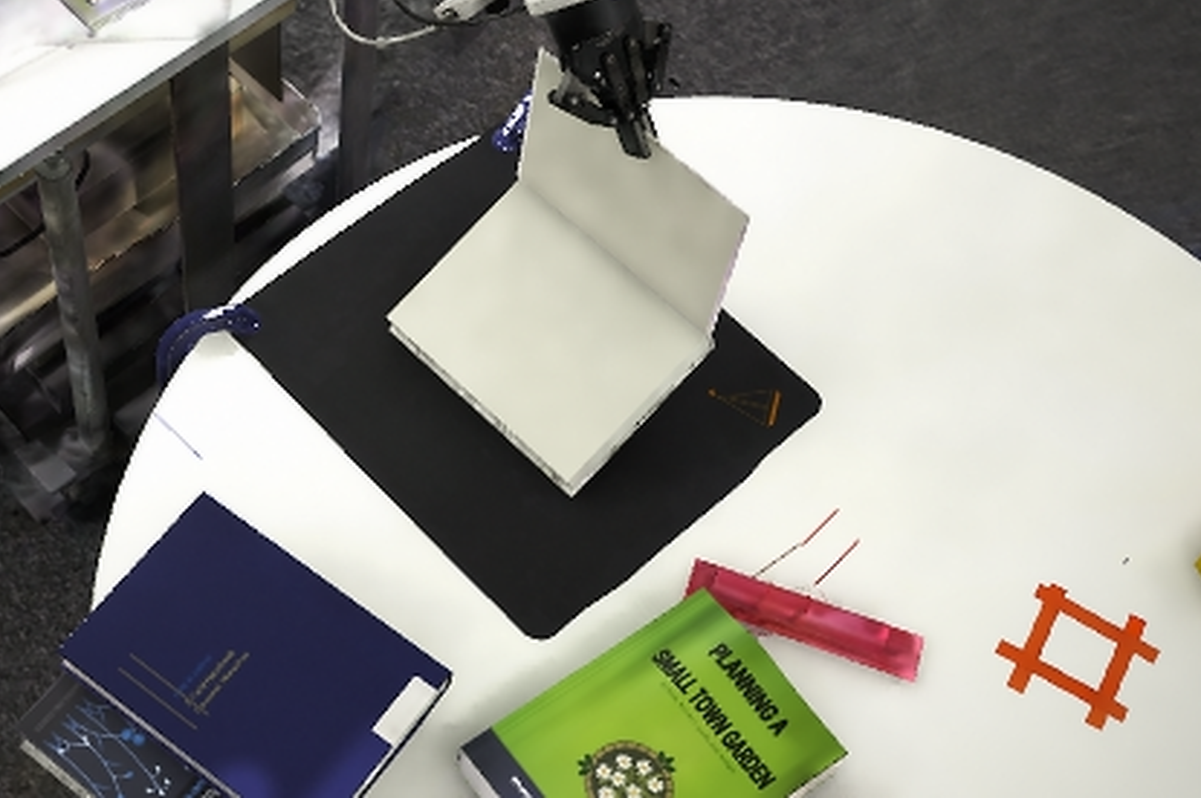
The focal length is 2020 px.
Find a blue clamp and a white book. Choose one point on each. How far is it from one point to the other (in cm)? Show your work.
Blue clamp: pixel (218, 319), depth ≈ 184.1 cm
White book: pixel (617, 307), depth ≈ 179.1 cm
Offset in the image plane ≈ 35.8 cm
Depth offset = 184.1 - 179.1 = 5.0 cm
Straight-line distance = sqrt(offset in the image plane^2 + depth offset^2) = sqrt(35.8^2 + 5.0^2) = 36.1 cm
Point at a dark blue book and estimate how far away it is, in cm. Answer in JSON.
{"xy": [79, 738], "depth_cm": 160.3}
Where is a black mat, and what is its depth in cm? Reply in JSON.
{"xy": [334, 339], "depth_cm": 186.8}
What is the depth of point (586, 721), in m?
1.624
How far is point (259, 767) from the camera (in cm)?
155.5
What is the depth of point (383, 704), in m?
1.586
